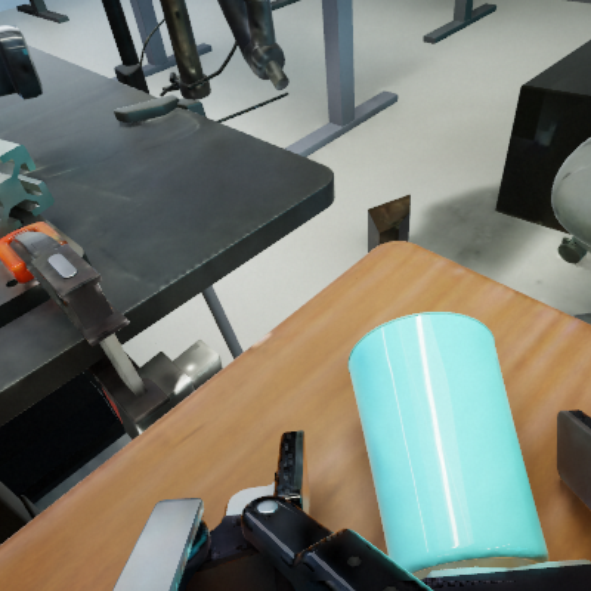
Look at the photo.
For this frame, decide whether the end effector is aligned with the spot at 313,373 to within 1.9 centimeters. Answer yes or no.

No.

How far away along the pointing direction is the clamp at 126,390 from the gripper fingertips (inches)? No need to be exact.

Roughly 3 inches.

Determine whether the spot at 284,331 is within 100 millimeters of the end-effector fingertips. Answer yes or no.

Yes.

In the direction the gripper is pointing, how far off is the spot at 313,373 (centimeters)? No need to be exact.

Roughly 4 centimeters.

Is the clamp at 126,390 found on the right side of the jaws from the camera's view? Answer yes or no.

No.

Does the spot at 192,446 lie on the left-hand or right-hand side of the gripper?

Left.

